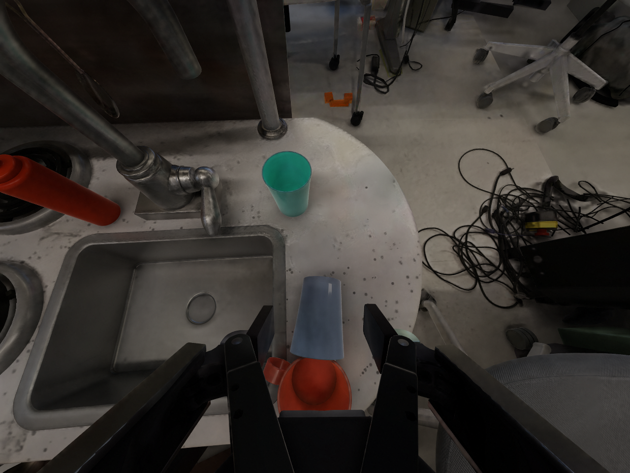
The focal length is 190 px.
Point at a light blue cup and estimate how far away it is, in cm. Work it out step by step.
Location: (317, 295)
Opposite edges: (296, 318), (342, 318)
Apparent span = 342 − 296 = 46 px
True span ≈ 4.1 cm
Distance from the camera = focal length × true span / apparent span = 190 × 4.1 / 46 = 16.9 cm
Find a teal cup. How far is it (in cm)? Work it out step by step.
Location: (288, 185)
Opposite edges: (276, 153), (306, 208)
Apparent span = √((306 − 276)² + (208 − 153)²) = 63 px
True span ≈ 7.1 cm
Distance from the camera = focal length × true span / apparent span = 190 × 7.1 / 63 = 21.4 cm
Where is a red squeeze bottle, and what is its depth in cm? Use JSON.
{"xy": [39, 183], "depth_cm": 16.7}
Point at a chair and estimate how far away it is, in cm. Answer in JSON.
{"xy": [542, 64], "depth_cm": 95.8}
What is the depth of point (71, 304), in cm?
21.2
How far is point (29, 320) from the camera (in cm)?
19.3
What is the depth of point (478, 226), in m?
0.850
